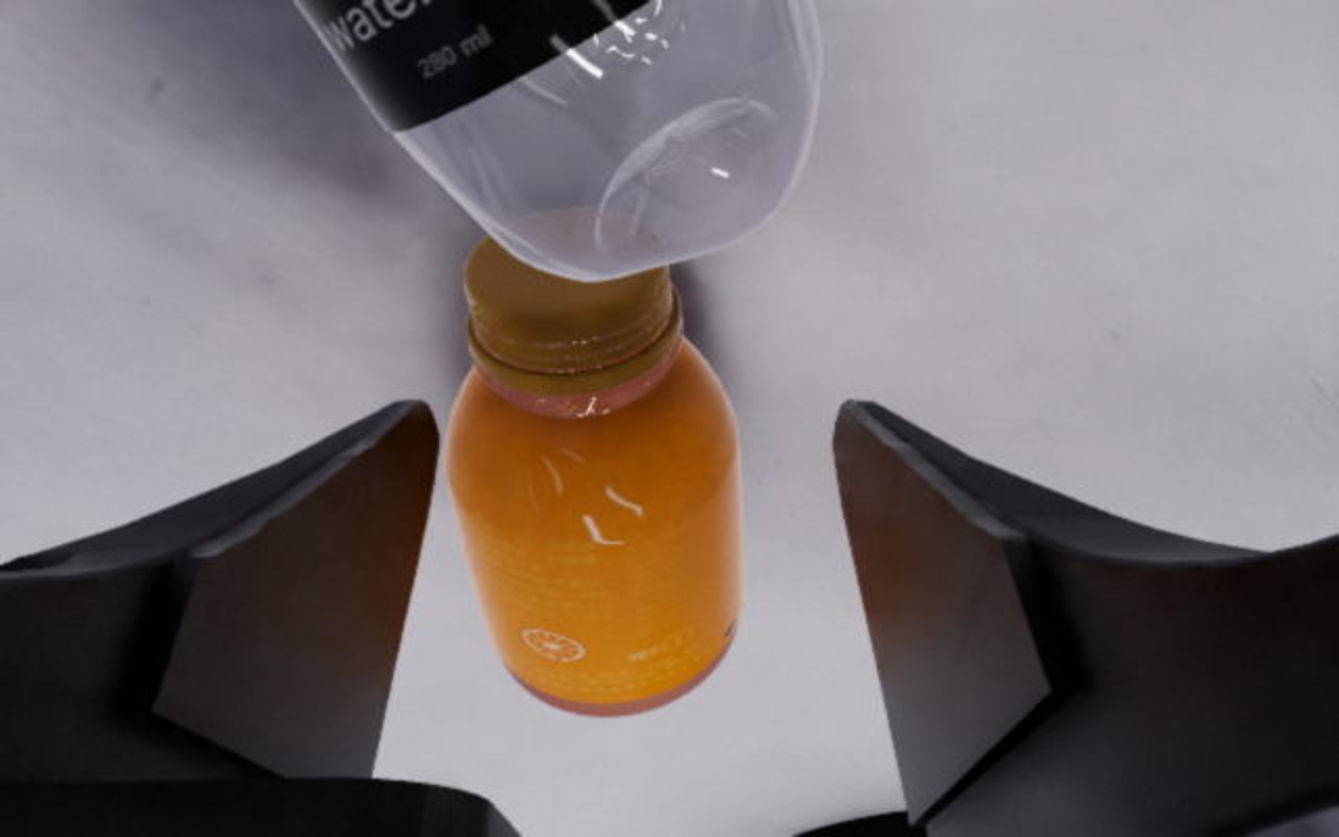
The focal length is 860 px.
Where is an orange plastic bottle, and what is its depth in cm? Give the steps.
Position in the image: (618, 599)
Edge pixels: (456, 525), (740, 487)
Size in the image = sqrt((740 - 456)**2 + (525 - 487)**2) = 287 px
Actual size ~ 5.9 cm
Depth = focal length * actual size / size in the image = 860 * 5.9 / 287 = 17.7 cm
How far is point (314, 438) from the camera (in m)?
0.23
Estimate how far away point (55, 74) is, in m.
0.16
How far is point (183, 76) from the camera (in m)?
0.16
